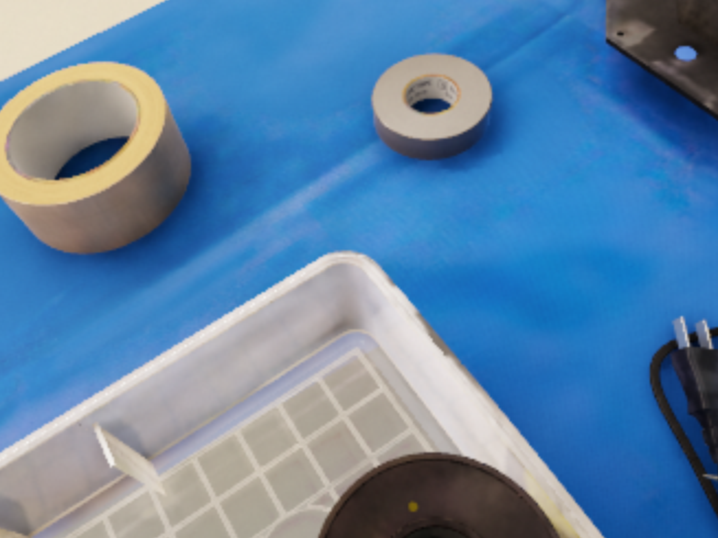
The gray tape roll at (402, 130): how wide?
I'd say 7.1 centimetres.
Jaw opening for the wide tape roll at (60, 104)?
The wide tape roll at (60, 104): about 10.2 centimetres.
